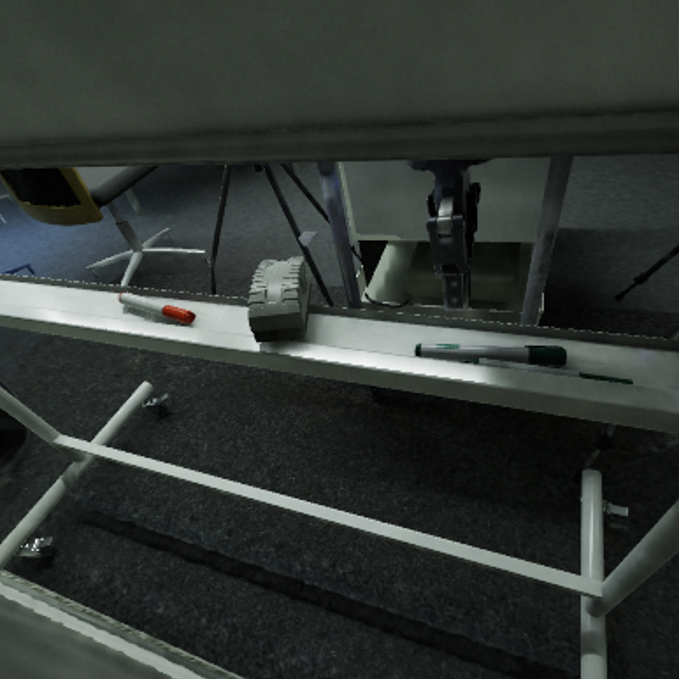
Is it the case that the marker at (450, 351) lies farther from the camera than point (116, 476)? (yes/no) No
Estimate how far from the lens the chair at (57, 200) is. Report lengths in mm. 1657mm
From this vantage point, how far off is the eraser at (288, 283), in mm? 436mm
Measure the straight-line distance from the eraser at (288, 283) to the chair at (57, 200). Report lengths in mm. 1648mm
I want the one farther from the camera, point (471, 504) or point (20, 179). Point (20, 179)
